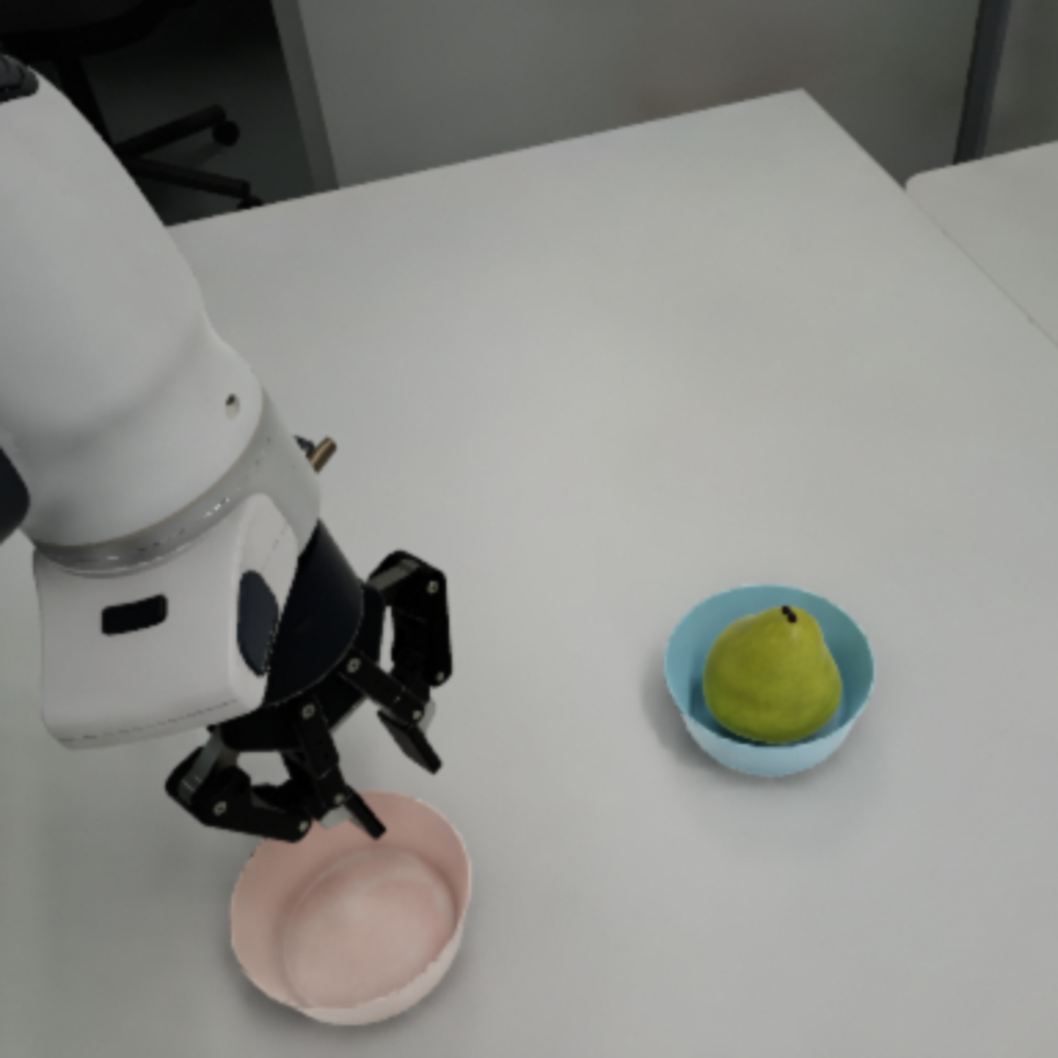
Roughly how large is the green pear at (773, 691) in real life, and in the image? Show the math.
Physical size ≈ 7.6 cm
Edge pixels: (748, 614), (790, 741)
Size in the image = sqrt((790 - 748)^2 + (741 - 614)^2) = 134 px
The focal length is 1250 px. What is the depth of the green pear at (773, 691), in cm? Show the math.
Distance from the camera = focal length * physical size / size in the image = 1250 * 7.6 / 134 = 70.9 cm
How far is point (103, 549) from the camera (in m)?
0.38
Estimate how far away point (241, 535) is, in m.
0.39
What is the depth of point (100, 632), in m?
0.38
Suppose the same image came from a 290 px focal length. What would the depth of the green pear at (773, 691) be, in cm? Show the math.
Distance from the camera = focal length * physical size / size in the image = 290 * 7.6 / 134 = 16.4 cm
